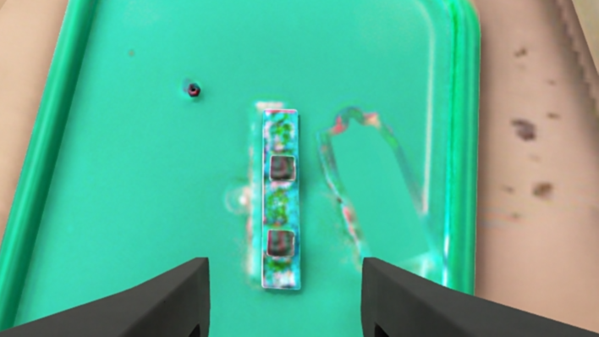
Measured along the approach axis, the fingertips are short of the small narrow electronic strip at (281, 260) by 5.0 cm.
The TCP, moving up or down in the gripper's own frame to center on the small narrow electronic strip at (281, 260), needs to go 2.2 cm down.
